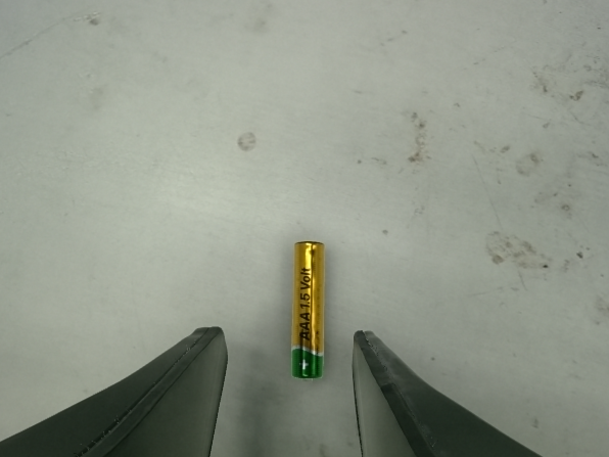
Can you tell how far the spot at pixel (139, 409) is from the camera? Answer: Approximately 6.9 centimetres
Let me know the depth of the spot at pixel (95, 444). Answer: Approximately 5.8 centimetres
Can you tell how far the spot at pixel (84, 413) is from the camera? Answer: Approximately 6.7 centimetres
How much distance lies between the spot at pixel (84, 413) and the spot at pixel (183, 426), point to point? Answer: Approximately 2.4 centimetres
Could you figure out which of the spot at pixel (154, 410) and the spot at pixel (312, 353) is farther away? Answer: The spot at pixel (312, 353)
